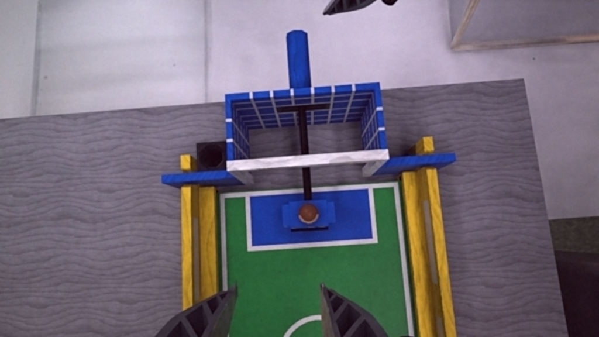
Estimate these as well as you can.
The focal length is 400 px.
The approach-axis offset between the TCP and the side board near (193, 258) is 2.7 inches.
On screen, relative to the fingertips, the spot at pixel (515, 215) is higher.
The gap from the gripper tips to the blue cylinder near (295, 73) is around 5.3 inches.
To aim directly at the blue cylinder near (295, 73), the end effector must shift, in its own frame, up.
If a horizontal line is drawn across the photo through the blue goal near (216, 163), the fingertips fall below it.
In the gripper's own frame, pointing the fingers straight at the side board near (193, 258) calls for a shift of 2.3 inches left and 1.1 inches down.
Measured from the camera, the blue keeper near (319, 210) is 9.3 inches away.
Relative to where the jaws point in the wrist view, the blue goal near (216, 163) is 0.7 inches up.
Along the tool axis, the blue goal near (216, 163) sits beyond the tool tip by 4.9 inches.
